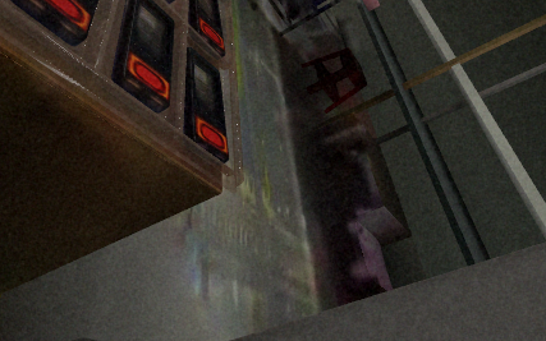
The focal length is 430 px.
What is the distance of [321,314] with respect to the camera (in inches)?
7.51

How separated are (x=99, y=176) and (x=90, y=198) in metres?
0.04

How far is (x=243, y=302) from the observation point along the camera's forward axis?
1.67 m

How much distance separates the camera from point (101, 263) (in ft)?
3.84

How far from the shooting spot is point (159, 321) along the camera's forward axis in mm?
1276

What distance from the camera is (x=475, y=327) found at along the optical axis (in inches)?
6.09

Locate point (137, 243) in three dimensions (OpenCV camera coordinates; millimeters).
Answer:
(-406, 201, 1306)

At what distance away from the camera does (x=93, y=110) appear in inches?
12.05

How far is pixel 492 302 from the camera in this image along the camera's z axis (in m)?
0.15

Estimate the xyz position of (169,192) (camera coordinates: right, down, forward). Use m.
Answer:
(-0.097, 0.016, 0.401)

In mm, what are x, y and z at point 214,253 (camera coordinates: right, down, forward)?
(-221, 286, 1621)

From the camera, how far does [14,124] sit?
309 mm

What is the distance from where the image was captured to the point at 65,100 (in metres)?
0.29
